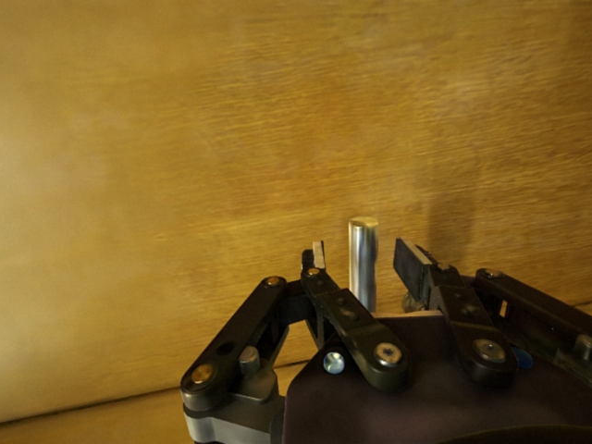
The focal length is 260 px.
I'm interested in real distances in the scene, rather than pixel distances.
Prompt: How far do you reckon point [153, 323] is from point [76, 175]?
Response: 13.0 centimeters.

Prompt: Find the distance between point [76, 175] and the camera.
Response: 18.0 centimeters.

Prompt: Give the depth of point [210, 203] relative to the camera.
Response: 19.4 centimeters.

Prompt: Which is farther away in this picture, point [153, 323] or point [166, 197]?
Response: Point [153, 323].

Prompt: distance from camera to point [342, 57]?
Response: 16.5 centimeters.

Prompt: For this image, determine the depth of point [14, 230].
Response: 19.1 centimeters.

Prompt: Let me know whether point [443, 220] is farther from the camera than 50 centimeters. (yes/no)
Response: No.

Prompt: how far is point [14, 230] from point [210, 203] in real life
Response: 13.3 centimeters.

